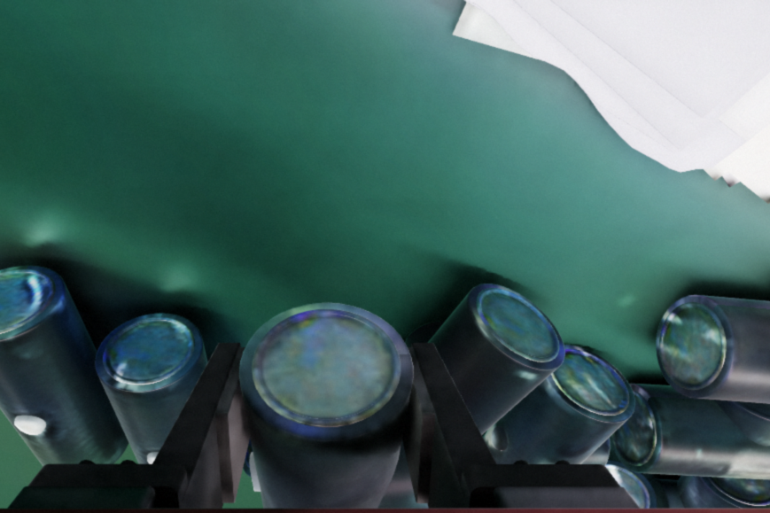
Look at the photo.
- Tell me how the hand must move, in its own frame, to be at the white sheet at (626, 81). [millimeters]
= 101 right; 90 up; 46 forward
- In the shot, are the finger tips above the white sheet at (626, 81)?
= no
